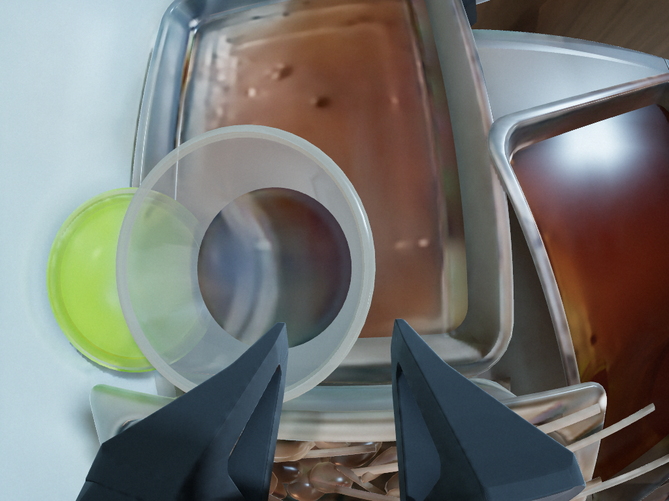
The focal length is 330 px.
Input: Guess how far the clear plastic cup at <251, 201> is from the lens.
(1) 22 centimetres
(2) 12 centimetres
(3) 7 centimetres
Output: (1)
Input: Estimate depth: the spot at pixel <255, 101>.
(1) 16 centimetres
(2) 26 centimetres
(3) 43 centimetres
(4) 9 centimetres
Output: (2)
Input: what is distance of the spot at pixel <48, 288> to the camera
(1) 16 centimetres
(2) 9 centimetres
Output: (1)
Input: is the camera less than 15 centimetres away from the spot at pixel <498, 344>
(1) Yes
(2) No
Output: (2)
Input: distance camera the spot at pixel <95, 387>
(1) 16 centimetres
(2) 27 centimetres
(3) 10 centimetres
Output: (1)
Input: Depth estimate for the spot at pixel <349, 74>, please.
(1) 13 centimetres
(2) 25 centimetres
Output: (2)
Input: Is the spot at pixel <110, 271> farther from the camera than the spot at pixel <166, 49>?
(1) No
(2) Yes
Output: (1)
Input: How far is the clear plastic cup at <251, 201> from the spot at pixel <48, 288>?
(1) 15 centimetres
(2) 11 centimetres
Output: (1)
